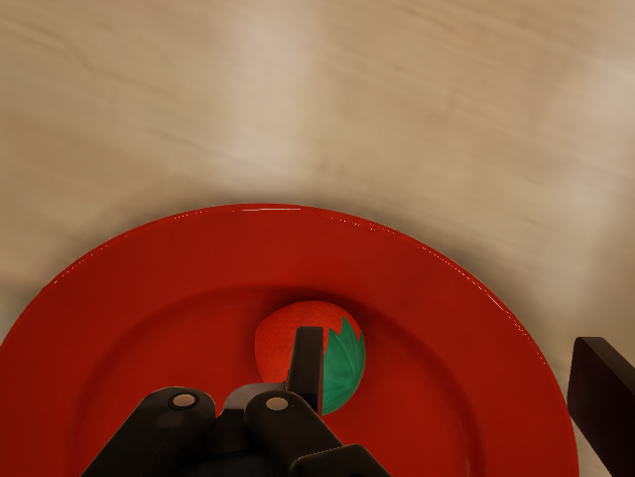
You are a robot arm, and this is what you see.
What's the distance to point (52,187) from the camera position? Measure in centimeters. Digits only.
25.5
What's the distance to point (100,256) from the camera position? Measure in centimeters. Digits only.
23.6
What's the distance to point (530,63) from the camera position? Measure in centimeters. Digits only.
23.3
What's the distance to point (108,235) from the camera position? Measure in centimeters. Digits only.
25.9
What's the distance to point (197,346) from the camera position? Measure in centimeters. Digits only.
26.8
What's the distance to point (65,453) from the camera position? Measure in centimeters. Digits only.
27.3
